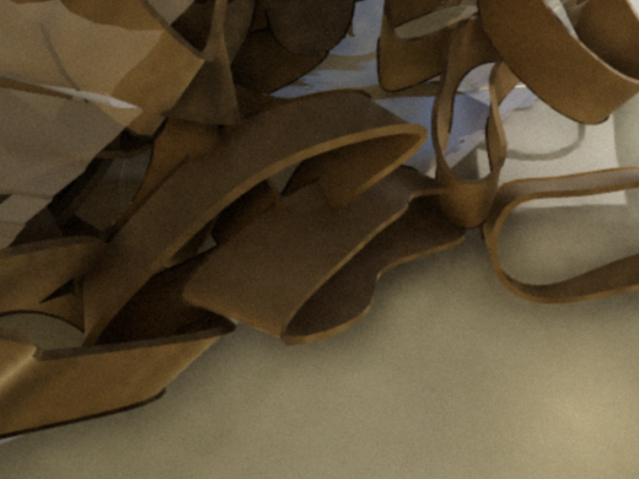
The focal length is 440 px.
- For the spot at column 548, row 150 and the spot at column 536, row 442, whose distance to the camera is larger?
- The spot at column 548, row 150.
- For the spot at column 392, row 218 and the spot at column 510, row 235, whose distance to the camera is larger?
- The spot at column 510, row 235.
- Where along the depth axis is the spot at column 177, row 383, counting from the camera? Measure in inches.
- 3.1 in.
- how far away is the spot at column 572, row 62 from the camera in this shot
Measure in inches.
- 2.9 in.
- Based on this photo, what's the distance between the spot at column 536, row 442 and the spot at column 177, row 383? Measure in inches.
- 2.3 in.
- Along the viewing direction, how far away is the spot at column 401, row 346? Measure in inches.
- 3.0 in.
